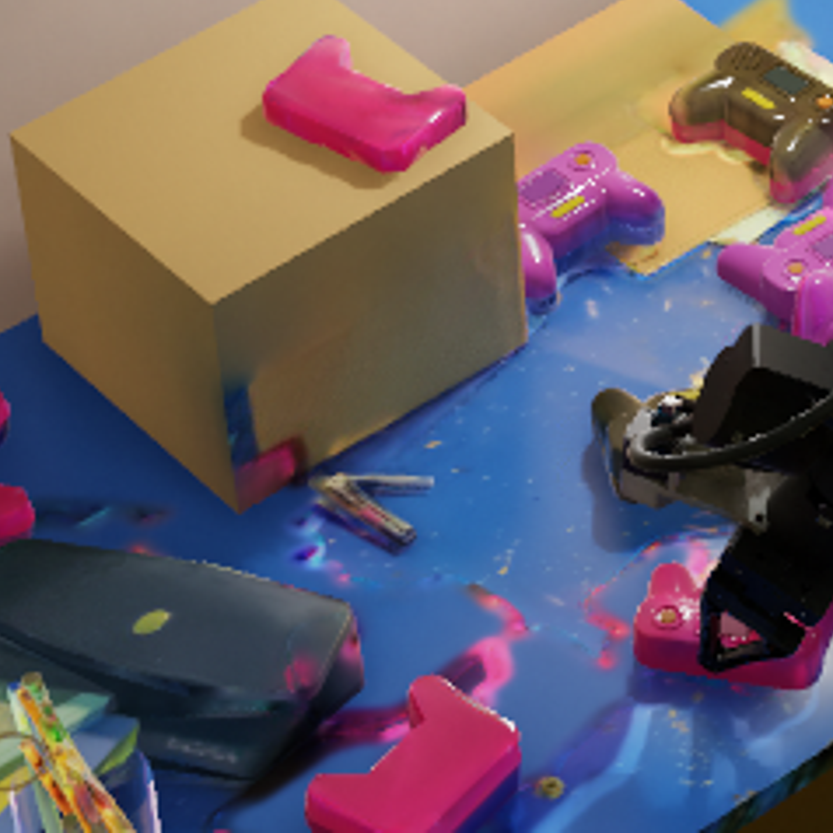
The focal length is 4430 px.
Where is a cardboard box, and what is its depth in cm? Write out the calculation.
Position in the image: (190, 197)
Opposite edges: (165, 49), (389, 423)
Apparent size = sqrt((389 - 165)**2 + (423 - 49)**2) = 436 px
True size ~ 26.8 cm
Depth = focal length * true size / apparent size = 4430 * 26.8 / 436 = 272.3 cm
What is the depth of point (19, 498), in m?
2.597
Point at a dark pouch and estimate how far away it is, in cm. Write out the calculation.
Position in the image: (204, 712)
Opposite edges: (7, 640), (359, 692)
Apparent size = sqrt((359 - 7)**2 + (692 - 640)**2) = 356 px
True size ~ 20.4 cm
Depth = focal length * true size / apparent size = 4430 * 20.4 / 356 = 253.9 cm
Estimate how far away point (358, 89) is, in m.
2.673
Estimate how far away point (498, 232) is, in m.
2.702
